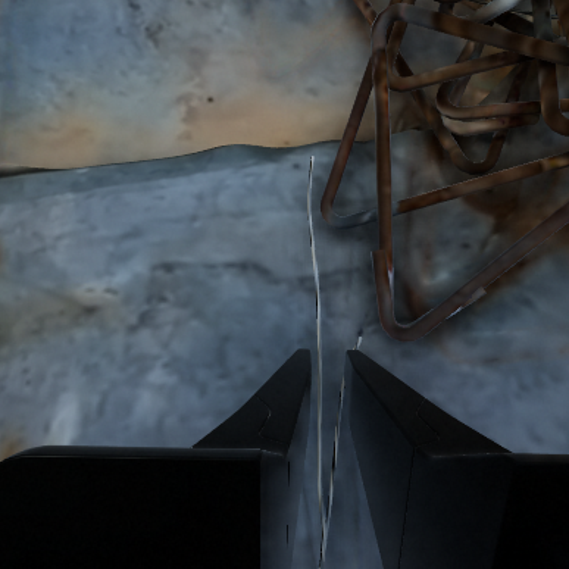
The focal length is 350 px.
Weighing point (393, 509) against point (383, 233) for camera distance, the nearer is point (393, 509).
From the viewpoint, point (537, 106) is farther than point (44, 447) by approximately 3.3 inches.
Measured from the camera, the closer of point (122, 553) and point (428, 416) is point (122, 553).
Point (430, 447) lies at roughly 2.3 inches from the camera.
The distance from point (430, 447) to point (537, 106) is 5.5 inches.
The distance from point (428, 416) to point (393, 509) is 0.7 inches.
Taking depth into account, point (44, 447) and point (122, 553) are 0.6 inches apart.
